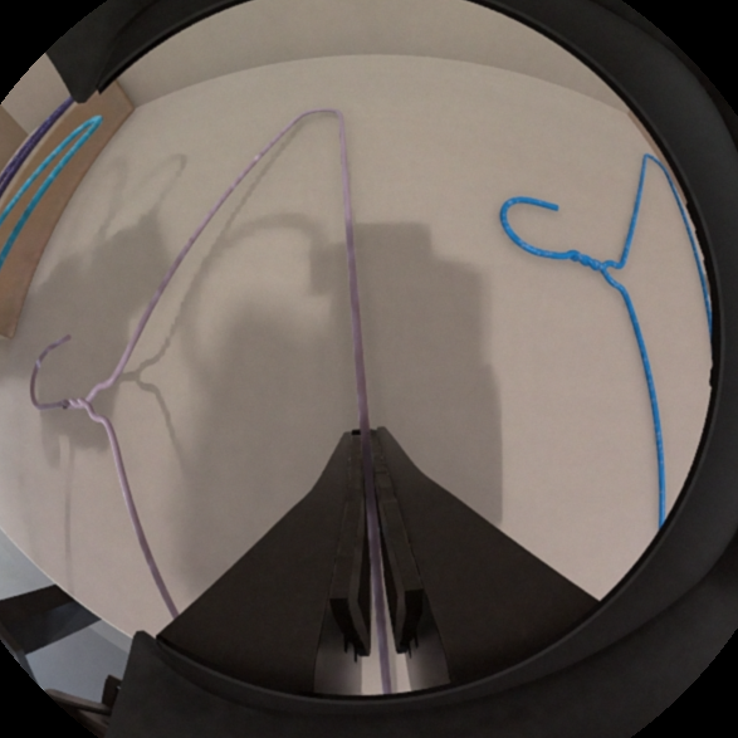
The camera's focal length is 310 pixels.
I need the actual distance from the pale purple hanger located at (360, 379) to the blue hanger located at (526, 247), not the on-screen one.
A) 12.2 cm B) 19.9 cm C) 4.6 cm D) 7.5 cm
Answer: A) 12.2 cm
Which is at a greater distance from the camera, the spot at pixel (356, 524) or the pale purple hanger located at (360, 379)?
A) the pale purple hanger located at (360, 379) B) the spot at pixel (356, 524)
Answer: A) the pale purple hanger located at (360, 379)
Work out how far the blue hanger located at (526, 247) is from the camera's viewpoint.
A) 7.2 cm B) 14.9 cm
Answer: B) 14.9 cm
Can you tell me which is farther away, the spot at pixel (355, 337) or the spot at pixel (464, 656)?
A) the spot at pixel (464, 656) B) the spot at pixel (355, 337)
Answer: B) the spot at pixel (355, 337)
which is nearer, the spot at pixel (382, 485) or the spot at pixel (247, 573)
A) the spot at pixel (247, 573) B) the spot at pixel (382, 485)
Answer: A) the spot at pixel (247, 573)
